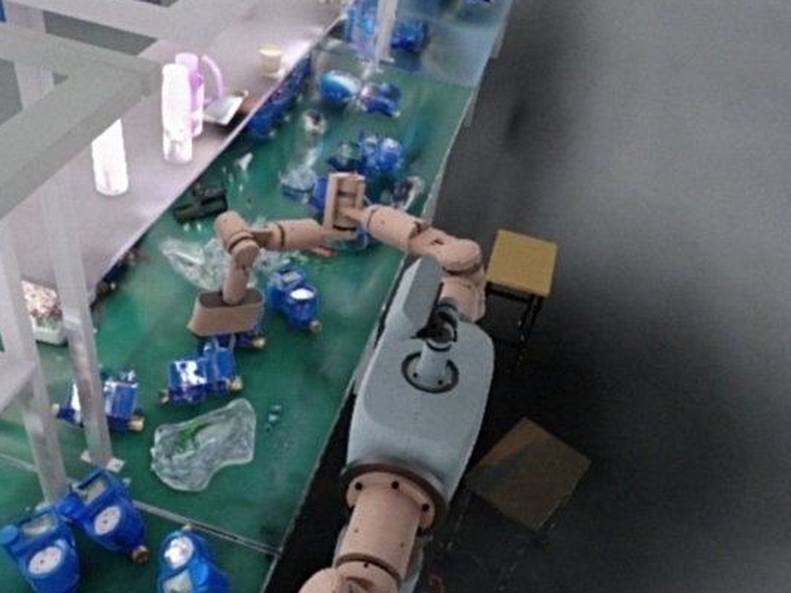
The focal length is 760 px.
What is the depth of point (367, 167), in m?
2.608
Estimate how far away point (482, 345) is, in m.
1.228
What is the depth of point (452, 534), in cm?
231.5
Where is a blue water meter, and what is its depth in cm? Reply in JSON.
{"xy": [36, 550], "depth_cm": 138.8}
